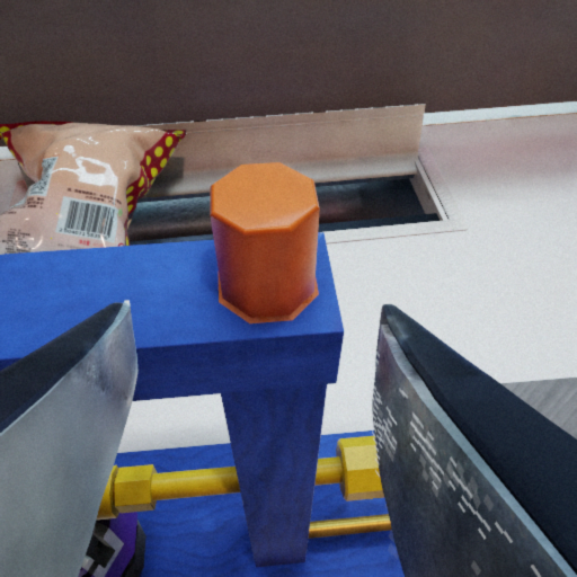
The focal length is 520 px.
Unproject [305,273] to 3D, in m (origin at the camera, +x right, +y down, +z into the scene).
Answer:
(0.004, -0.003, 0.105)

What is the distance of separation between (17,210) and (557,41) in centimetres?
49.0

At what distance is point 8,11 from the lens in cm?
40.2

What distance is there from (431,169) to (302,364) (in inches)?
16.89

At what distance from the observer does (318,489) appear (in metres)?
0.30

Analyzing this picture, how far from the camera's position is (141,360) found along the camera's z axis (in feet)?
0.36

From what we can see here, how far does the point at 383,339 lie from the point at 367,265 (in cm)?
36.3

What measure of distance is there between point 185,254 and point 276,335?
0.104 ft

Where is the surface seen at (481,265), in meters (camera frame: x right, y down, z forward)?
(0.158, -0.019, 0.425)

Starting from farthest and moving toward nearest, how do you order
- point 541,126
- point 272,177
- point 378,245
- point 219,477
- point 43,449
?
point 541,126
point 378,245
point 219,477
point 272,177
point 43,449

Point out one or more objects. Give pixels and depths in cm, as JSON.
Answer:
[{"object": "orange octagonal prism", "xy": [258, 267], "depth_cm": 9.7}]

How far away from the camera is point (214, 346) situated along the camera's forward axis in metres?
0.11

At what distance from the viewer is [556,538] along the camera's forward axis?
0.04 meters

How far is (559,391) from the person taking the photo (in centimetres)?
21.6

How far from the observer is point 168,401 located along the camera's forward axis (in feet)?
1.14

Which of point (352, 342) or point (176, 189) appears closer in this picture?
point (352, 342)

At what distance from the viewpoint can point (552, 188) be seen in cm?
48.7

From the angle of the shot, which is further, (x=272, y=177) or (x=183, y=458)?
(x=183, y=458)
